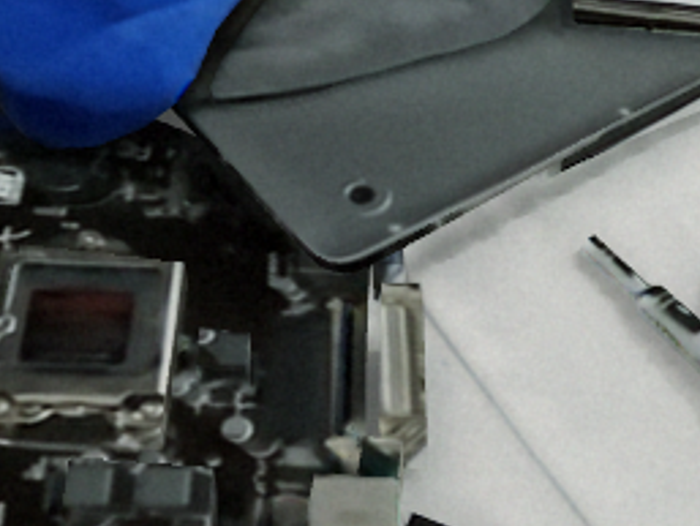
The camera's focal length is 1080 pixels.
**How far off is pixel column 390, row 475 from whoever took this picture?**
The range from the camera to pixel column 390, row 475 is 284 millimetres.

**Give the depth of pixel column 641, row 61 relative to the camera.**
Pixel column 641, row 61 is at a depth of 379 millimetres.

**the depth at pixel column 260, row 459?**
Pixel column 260, row 459 appears at a camera distance of 301 millimetres.

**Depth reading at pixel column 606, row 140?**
In camera coordinates, pixel column 606, row 140 has a depth of 397 millimetres.

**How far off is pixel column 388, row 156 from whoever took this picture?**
In this image, the depth of pixel column 388, row 156 is roughly 346 millimetres.

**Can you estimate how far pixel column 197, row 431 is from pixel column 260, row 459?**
Pixel column 260, row 459 and pixel column 197, row 431 are 20 millimetres apart.

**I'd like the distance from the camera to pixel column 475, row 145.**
Judging by eye, pixel column 475, row 145 is 349 millimetres from the camera.

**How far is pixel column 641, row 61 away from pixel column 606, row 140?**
The 3D distance between pixel column 641, row 61 and pixel column 606, row 140 comes to 33 millimetres.

